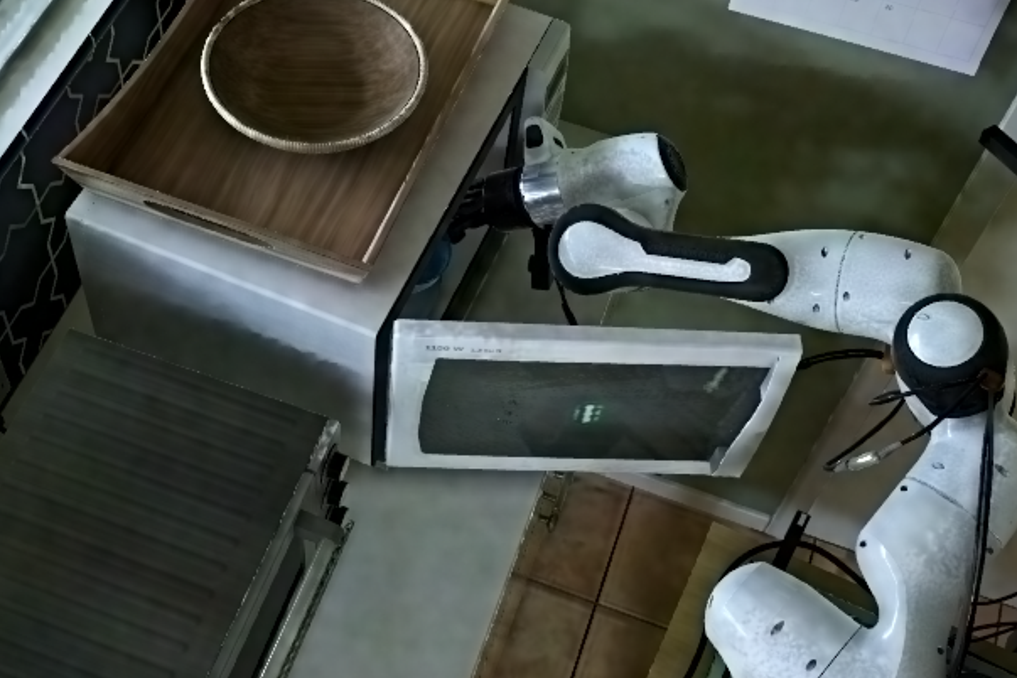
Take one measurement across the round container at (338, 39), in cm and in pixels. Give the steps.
Actual size ≈ 25.2 cm
Opposite edges: (200, 69), (428, 69)
Apparent size = 428 − 200 = 228 px
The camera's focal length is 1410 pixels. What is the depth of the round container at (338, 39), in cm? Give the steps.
Distance from the camera = focal length × actual size / apparent size = 1410 × 25.2 / 228 = 155.8 cm
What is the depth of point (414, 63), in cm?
158.5
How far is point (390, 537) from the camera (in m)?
1.660
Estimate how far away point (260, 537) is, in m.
1.373
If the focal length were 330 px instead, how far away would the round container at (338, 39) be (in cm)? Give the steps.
Distance from the camera = focal length × actual size / apparent size = 330 × 25.2 / 228 = 36.5 cm
